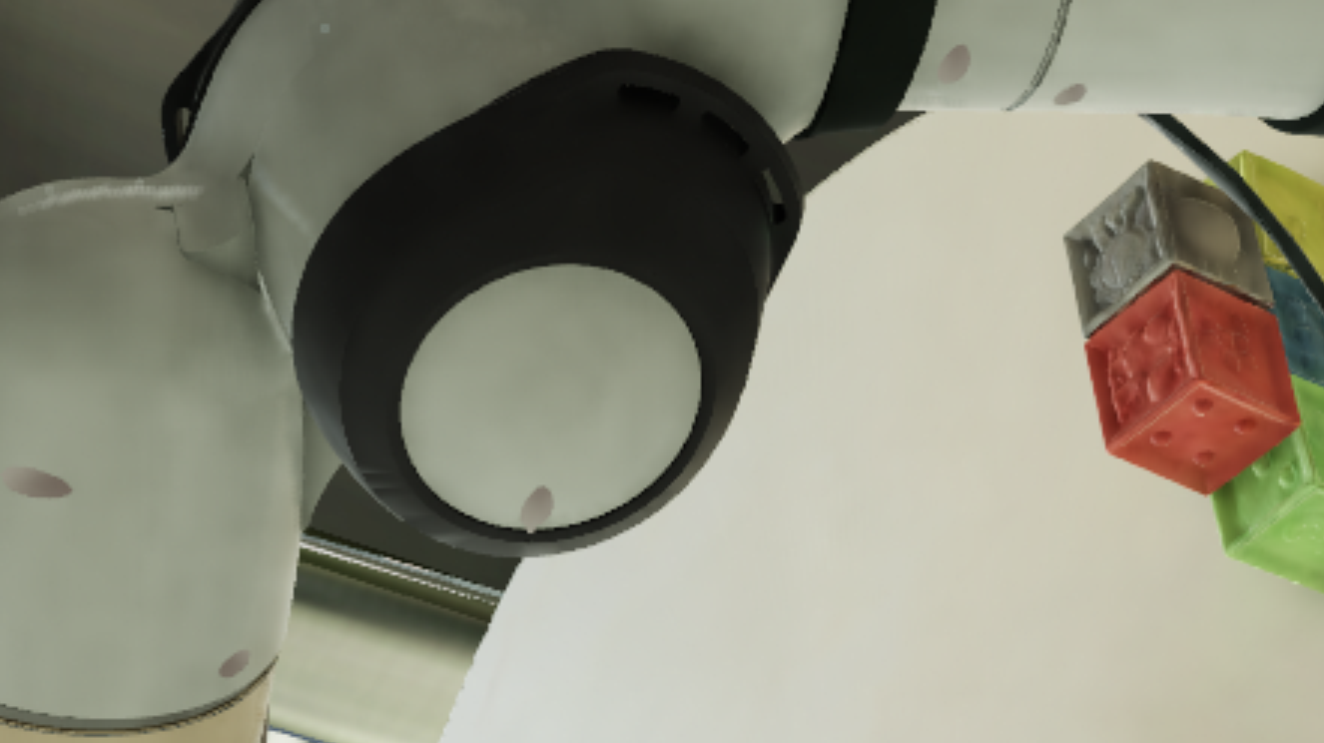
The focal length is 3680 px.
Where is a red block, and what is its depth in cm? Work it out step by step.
Position in the image: (1187, 340)
Endpoints: (1129, 306), (1252, 461)
Apparent size = sqrt((1252 - 1129)**2 + (461 - 306)**2) = 198 px
Actual size ~ 7.6 cm
Distance from the camera = focal length * actual size / apparent size = 3680 * 7.6 / 198 = 141.3 cm
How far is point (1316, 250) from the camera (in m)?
1.489
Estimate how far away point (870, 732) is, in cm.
166.3
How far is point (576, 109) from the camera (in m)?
0.813
